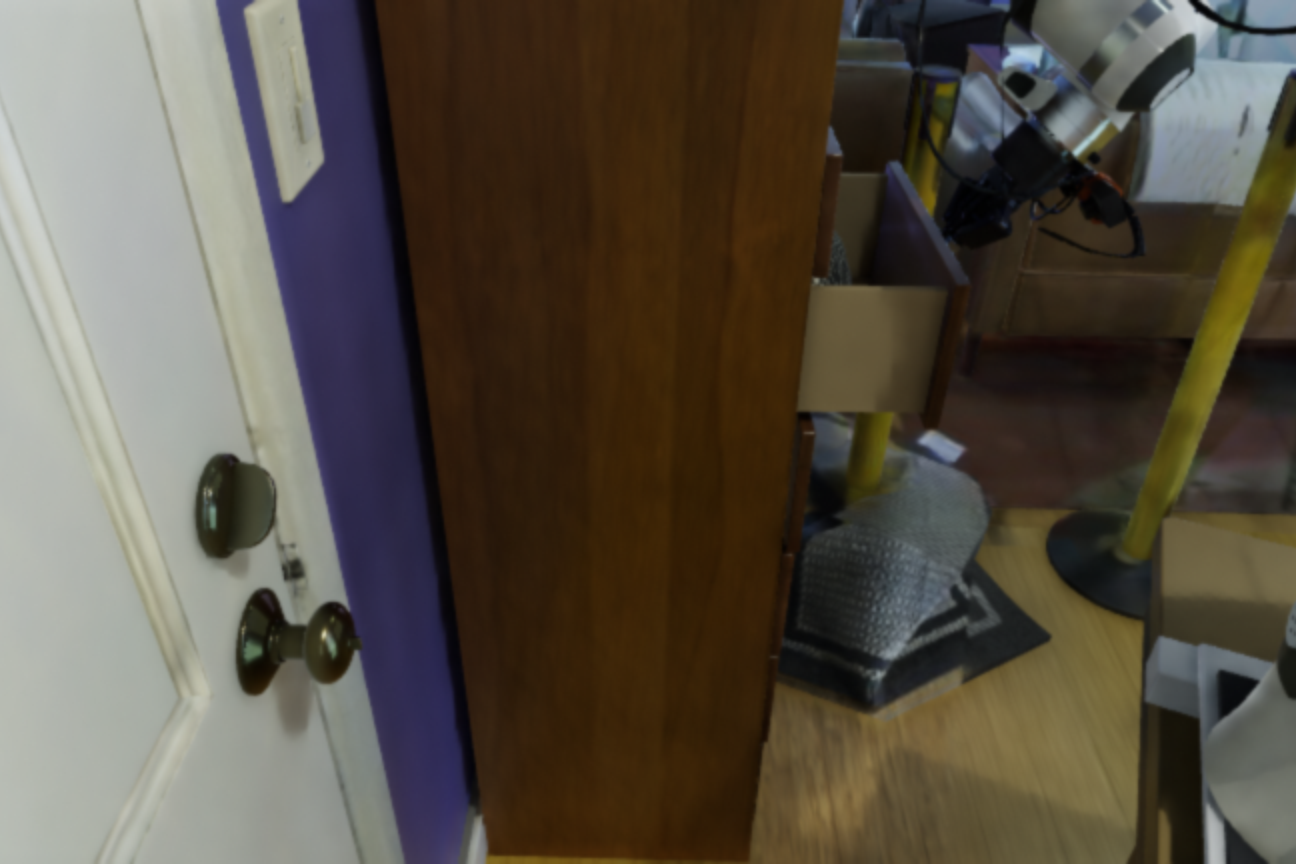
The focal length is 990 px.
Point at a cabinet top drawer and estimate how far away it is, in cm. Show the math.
Location: (833, 155)
Opposite edges: (820, 277), (836, 142)
Apparent size = sqrt((836 - 820)**2 + (277 - 142)**2) = 136 px
Actual size ~ 12.7 cm
Distance = focal length * actual size / apparent size = 990 * 12.7 / 136 = 92.4 cm
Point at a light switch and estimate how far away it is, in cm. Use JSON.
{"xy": [279, 53], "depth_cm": 64.1}
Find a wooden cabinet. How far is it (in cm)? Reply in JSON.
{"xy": [581, 601], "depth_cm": 119.5}
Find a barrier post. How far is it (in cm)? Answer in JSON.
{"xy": [1105, 537], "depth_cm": 209.7}
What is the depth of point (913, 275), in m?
1.119
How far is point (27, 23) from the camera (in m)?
0.401
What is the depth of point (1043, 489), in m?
2.281
